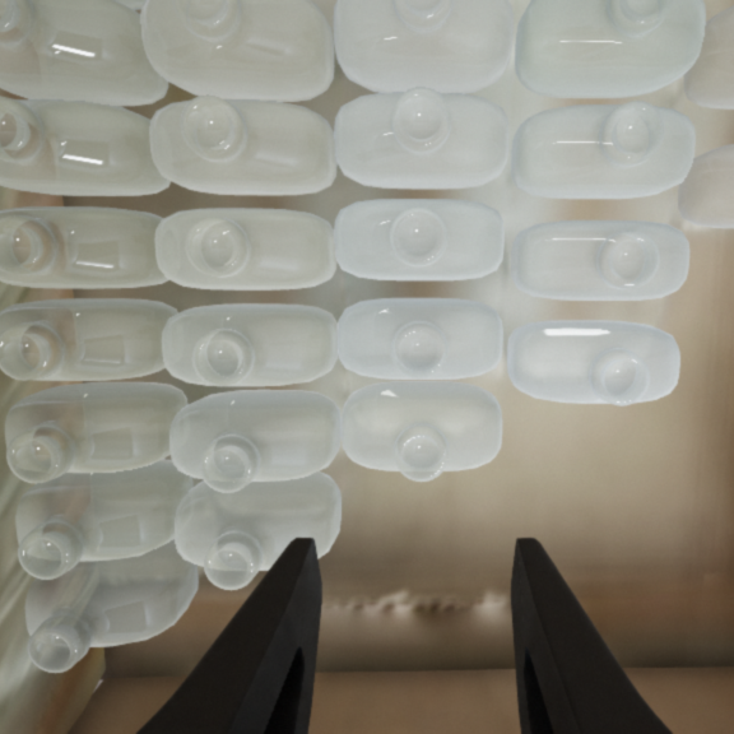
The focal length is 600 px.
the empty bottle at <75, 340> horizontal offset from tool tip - Left 74 millimeters
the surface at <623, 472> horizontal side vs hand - Right
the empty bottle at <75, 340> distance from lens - 130 millimeters
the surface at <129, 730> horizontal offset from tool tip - Left 79 millimeters
